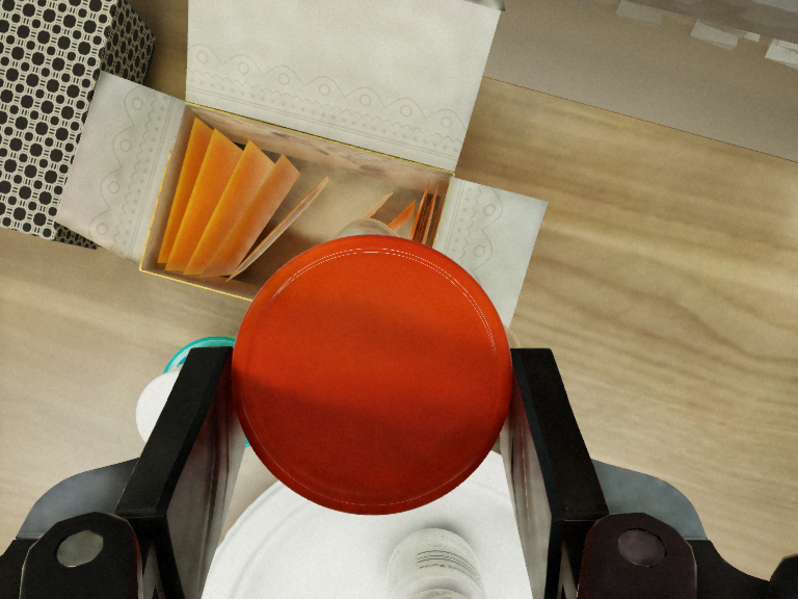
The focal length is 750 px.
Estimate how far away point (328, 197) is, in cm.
37.3
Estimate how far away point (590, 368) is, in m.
0.376
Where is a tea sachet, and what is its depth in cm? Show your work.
Location: (242, 237)
Endpoints: (215, 276), (291, 163)
Size in pixels = √((291 − 215)² + (276 − 163)²) = 136 px
True size ≈ 6.0 cm
Depth = focal length × true size / size in pixels = 750 × 6.0 / 136 = 33.1 cm
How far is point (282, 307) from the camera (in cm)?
11.6
